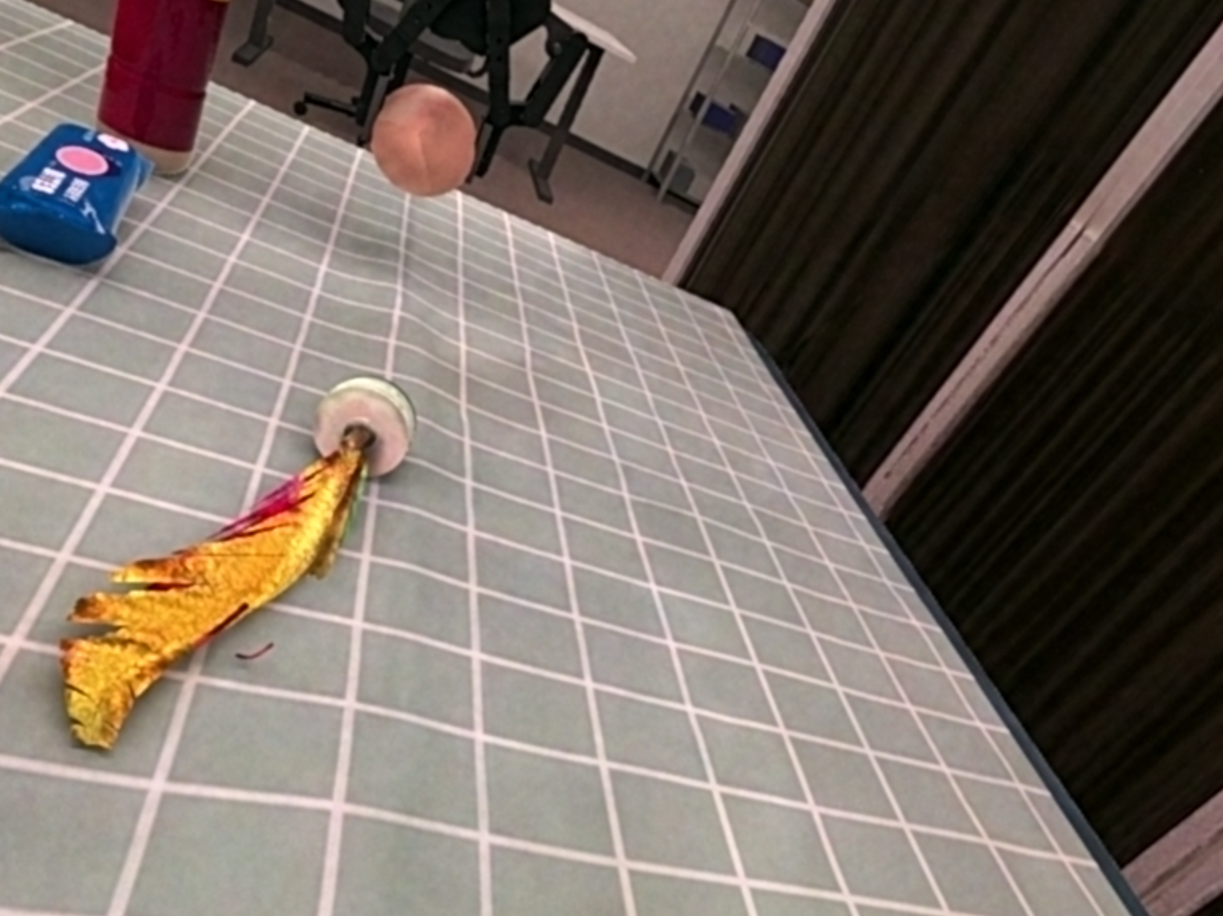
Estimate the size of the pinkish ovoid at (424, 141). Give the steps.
Physical size: about 5.8 cm
Endpoints: (371, 141), (473, 141)
Size in the image = 473 - 371 = 102 px
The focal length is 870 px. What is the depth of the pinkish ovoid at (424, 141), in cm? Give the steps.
Distance = focal length * physical size / size in the image = 870 * 5.8 / 102 = 49.5 cm
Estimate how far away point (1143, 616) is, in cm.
75.2
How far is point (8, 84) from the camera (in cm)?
54.4
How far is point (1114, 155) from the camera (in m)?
0.832
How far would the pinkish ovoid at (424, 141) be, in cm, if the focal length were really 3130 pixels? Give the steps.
Distance = focal length * physical size / size in the image = 3130 * 5.8 / 102 = 178.0 cm
